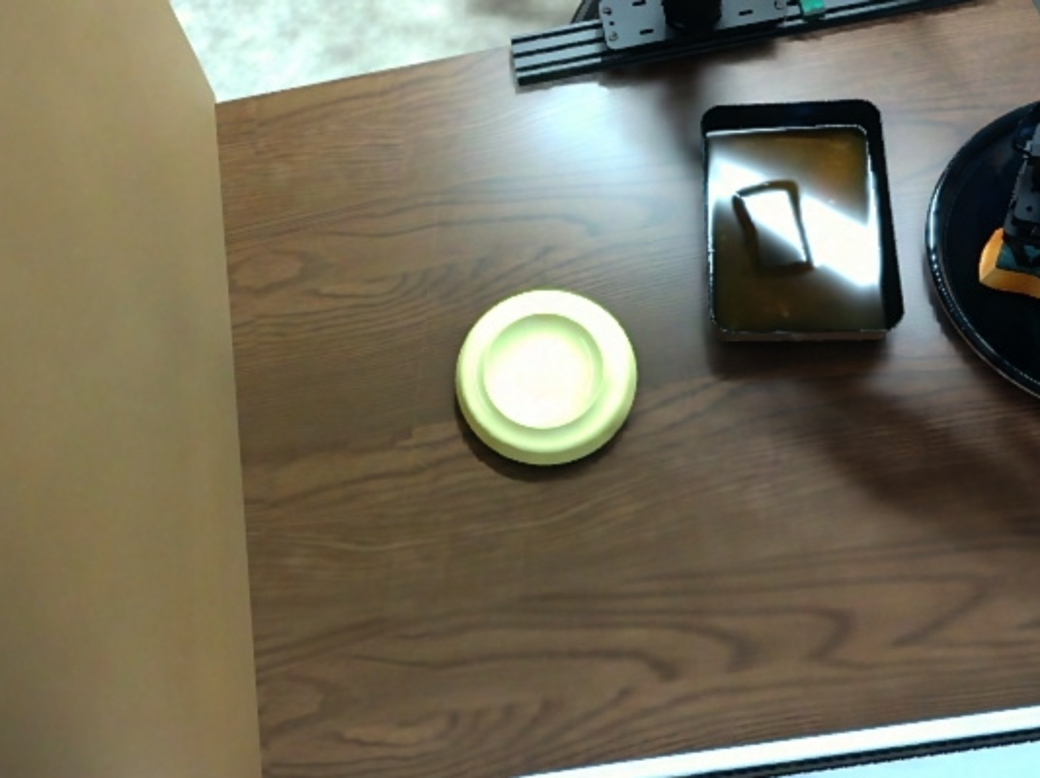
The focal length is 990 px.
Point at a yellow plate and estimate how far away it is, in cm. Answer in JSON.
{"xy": [533, 346], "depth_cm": 99.8}
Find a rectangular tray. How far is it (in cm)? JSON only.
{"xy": [785, 219], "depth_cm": 103.8}
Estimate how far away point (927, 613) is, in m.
0.90
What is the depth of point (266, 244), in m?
1.12
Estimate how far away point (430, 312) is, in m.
1.07
